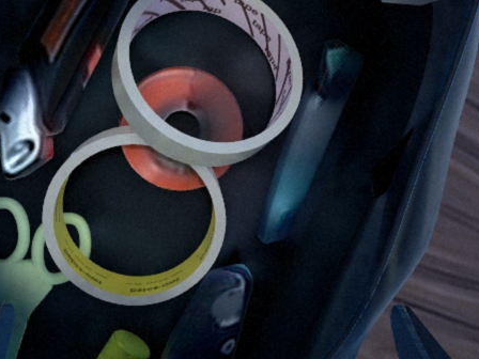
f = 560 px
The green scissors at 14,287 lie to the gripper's left.
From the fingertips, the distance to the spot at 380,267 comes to 5.6 cm.
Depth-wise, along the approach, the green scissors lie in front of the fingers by 11.5 cm.
